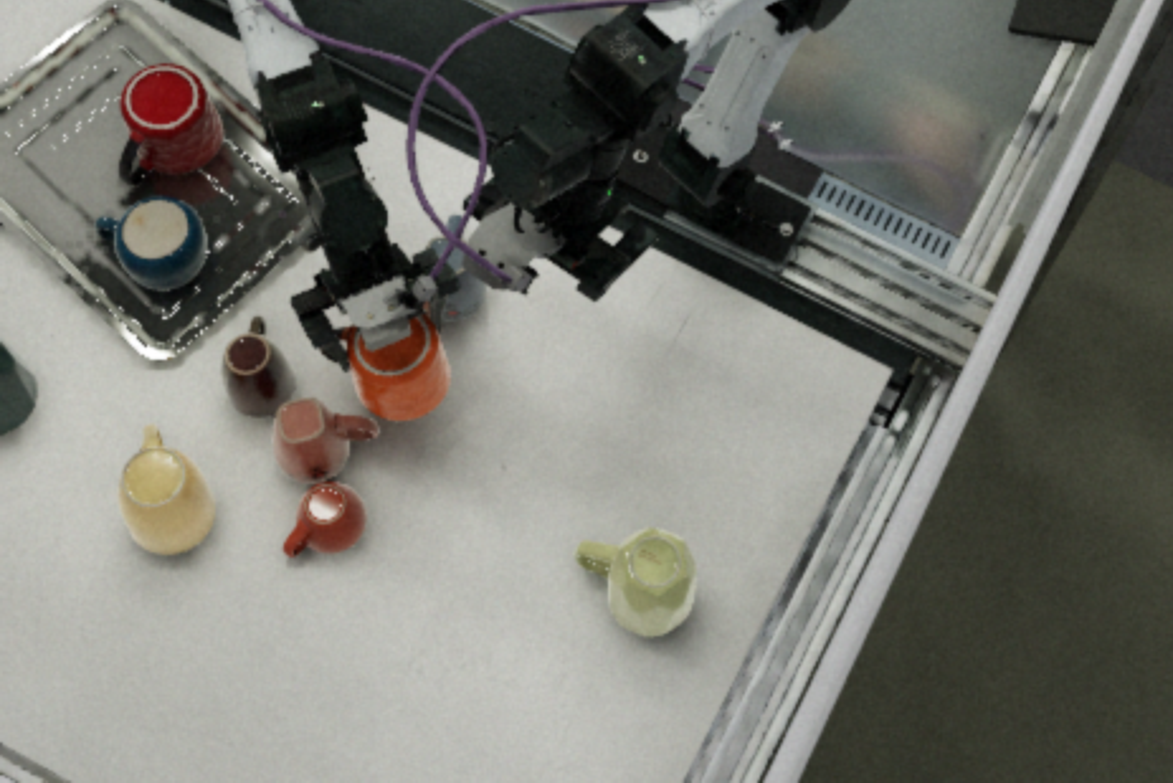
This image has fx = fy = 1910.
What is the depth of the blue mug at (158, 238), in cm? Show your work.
Physical size: about 9.0 cm
Edges: (133, 205), (189, 279)
Apparent size = sqrt((189 - 133)^2 + (279 - 205)^2) = 93 px
Depth = focal length * physical size / apparent size = 1910 * 9.0 / 93 = 184.8 cm
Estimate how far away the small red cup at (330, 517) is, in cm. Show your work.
Physical size: about 7.1 cm
Edges: (318, 552), (343, 484)
Apparent size = sqrt((343 - 318)^2 + (552 - 484)^2) = 72 px
Depth = focal length * physical size / apparent size = 1910 * 7.1 / 72 = 188.3 cm
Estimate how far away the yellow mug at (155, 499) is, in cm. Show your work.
Physical size: about 8.2 cm
Edges: (129, 526), (194, 461)
Apparent size = sqrt((194 - 129)^2 + (526 - 461)^2) = 92 px
Depth = focal length * physical size / apparent size = 1910 * 8.2 / 92 = 170.2 cm
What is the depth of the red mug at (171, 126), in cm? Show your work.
Physical size: about 11.6 cm
Edges: (171, 63), (171, 174)
Apparent size = 174 - 63 = 111 px
Depth = focal length * physical size / apparent size = 1910 * 11.6 / 111 = 199.6 cm
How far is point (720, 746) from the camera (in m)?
1.79
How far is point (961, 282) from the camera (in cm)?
200.7
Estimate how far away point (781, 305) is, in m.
1.99
